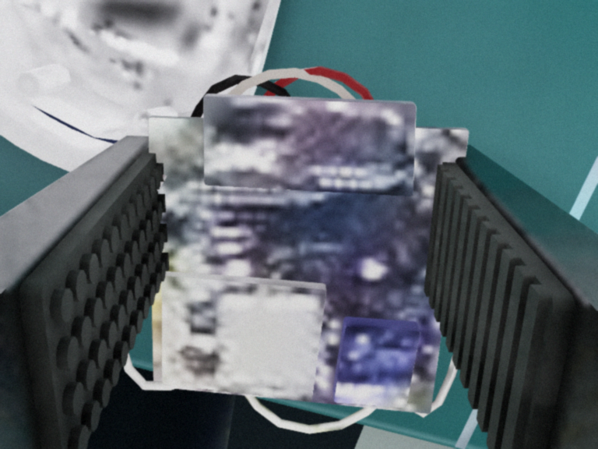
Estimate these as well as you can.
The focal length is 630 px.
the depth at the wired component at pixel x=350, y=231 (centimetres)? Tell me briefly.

10 centimeters or so.

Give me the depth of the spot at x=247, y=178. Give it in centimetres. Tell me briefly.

Looks like 10 centimeters.

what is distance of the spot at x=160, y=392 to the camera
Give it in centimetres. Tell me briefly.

About 45 centimeters from the camera.

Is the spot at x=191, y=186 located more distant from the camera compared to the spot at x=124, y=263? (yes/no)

yes

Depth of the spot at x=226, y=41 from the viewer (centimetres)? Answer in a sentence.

It's roughly 16 centimeters from the lens.

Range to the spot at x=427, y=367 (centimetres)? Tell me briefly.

Around 11 centimeters.

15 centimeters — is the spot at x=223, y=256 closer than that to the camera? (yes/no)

yes

